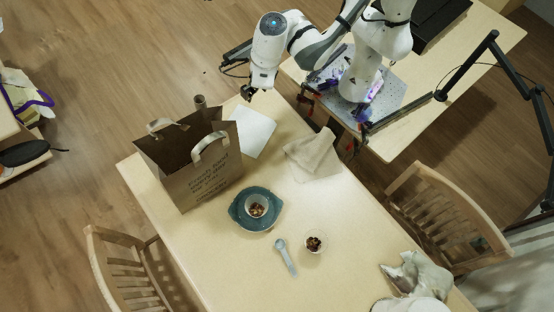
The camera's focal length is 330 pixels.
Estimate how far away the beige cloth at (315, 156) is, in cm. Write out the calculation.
Real size ≈ 21.2 cm
Edges: (290, 167), (334, 148)
Size in the image = sqrt((334 - 290)^2 + (167 - 148)^2) = 48 px
Depth = focal length * real size / size in the image = 330 * 21.2 / 48 = 145.8 cm
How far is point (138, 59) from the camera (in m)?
2.532
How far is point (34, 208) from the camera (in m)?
1.998
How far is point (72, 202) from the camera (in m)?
2.029
